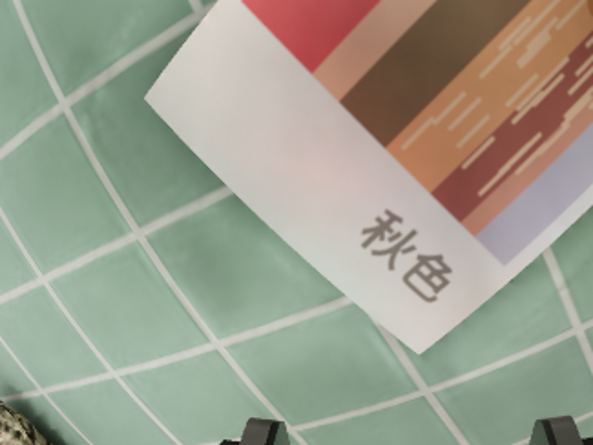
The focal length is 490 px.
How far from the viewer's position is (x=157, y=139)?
11.6 centimetres

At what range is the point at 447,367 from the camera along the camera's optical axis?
0.421ft

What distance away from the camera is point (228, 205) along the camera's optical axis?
0.120 metres

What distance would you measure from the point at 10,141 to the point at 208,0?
0.075 metres

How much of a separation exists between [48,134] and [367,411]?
0.389ft

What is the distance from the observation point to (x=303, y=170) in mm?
108

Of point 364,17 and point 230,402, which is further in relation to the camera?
point 230,402

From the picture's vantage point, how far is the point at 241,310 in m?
0.132

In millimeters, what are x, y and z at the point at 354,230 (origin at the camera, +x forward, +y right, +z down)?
(111, 13, 2)

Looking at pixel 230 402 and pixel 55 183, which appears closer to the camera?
pixel 55 183

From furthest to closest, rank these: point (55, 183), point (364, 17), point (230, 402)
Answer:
point (230, 402) → point (55, 183) → point (364, 17)

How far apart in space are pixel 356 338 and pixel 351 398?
0.078 feet

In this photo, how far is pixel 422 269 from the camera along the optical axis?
0.367ft

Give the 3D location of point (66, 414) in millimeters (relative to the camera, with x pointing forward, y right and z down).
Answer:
(178, -95, 80)

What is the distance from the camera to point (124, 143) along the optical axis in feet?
0.390

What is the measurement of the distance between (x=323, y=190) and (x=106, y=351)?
3.81 inches

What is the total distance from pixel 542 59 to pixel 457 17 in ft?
0.066

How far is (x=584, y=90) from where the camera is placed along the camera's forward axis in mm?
87

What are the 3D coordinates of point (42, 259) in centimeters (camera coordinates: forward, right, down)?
(14.3, -8.0, 1.5)

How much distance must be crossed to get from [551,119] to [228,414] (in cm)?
13.0

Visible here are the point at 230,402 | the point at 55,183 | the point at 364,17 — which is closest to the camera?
the point at 364,17

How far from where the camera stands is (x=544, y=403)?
0.130 metres
